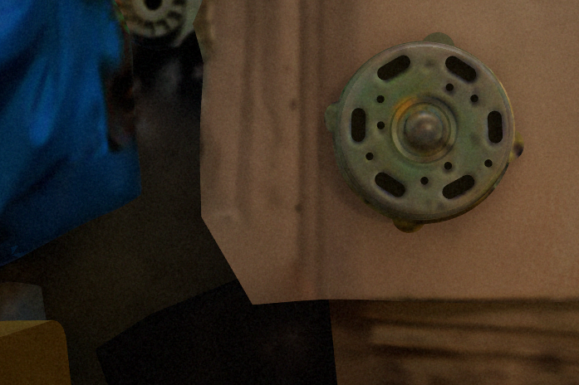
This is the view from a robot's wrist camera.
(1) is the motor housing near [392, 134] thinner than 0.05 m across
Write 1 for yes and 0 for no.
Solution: 0
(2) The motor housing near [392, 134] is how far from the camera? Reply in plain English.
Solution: The depth is 0.309 m.
